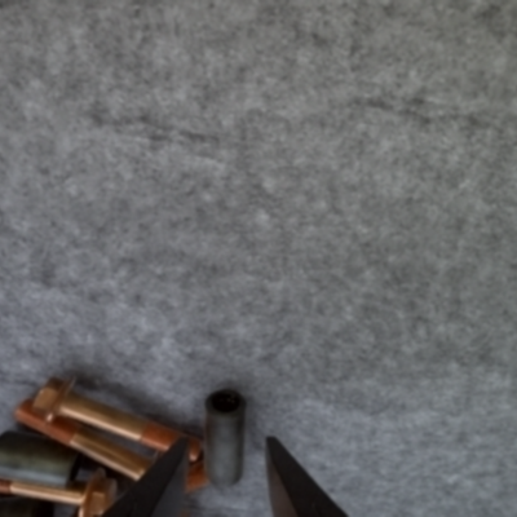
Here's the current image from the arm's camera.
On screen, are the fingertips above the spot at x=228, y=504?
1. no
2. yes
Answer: 2.
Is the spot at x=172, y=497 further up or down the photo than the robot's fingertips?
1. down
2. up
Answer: 1.
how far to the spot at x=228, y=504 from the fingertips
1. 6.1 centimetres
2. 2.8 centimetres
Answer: 1.
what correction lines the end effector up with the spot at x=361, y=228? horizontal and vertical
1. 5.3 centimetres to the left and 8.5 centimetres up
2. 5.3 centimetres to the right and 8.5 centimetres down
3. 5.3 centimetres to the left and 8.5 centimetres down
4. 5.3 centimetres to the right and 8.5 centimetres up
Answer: 4.
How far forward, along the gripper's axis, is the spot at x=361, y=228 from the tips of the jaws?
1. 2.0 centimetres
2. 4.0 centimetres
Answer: 1.
